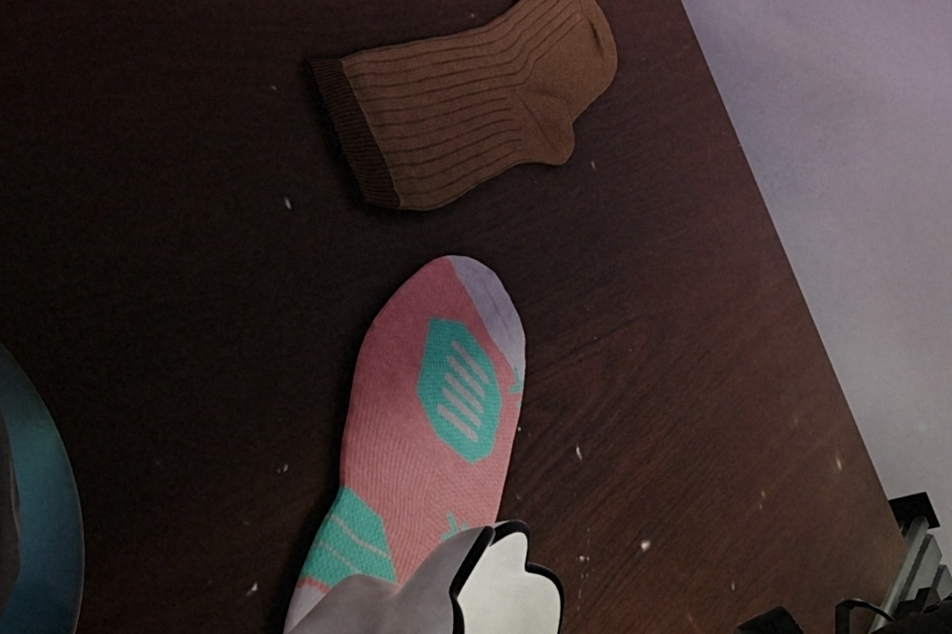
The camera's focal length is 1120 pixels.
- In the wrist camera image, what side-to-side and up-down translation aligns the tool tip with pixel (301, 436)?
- 4.3 inches to the left; 7.3 inches down
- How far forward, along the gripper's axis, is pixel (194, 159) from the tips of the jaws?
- ~13.7 inches
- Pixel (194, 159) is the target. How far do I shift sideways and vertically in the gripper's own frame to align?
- 5.9 inches to the left; 3.5 inches down
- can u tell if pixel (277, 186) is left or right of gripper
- left
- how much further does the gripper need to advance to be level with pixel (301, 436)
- ~12.0 inches
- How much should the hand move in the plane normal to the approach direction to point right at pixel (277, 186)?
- 5.0 inches to the left; 4.2 inches down
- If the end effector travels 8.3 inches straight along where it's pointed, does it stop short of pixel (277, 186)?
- yes
